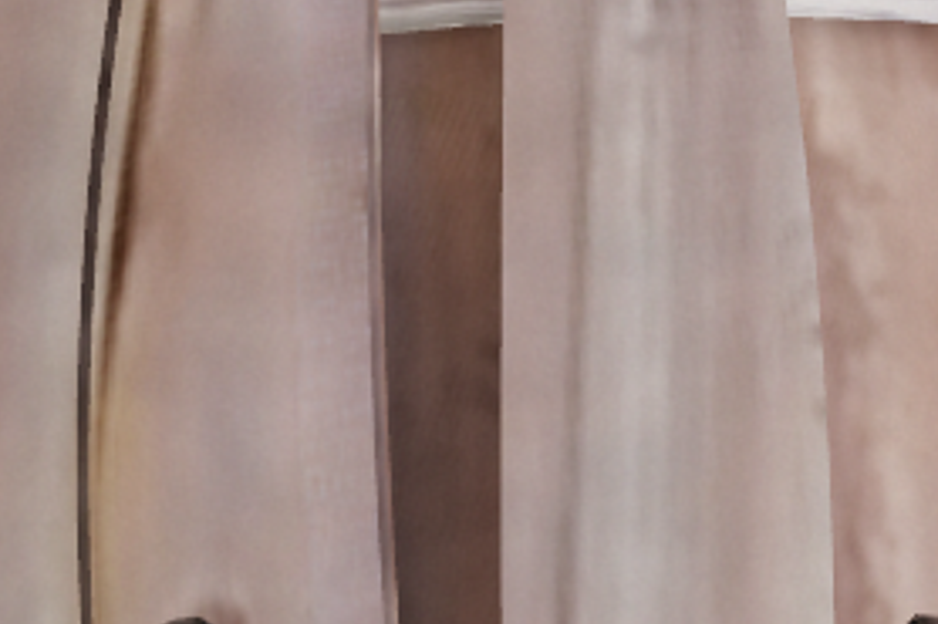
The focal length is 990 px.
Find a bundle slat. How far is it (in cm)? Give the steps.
Location: (649, 591)
Endpoints: (503, 462), (829, 462)
Apparent span = 829 − 503 = 326 px
Actual span ≈ 5.6 cm
Distance from the camera = focal length × actual span / apparent span = 990 × 5.6 / 326 = 17.0 cm
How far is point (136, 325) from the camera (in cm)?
17.1
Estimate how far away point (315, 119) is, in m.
0.18
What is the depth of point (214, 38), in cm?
18.0
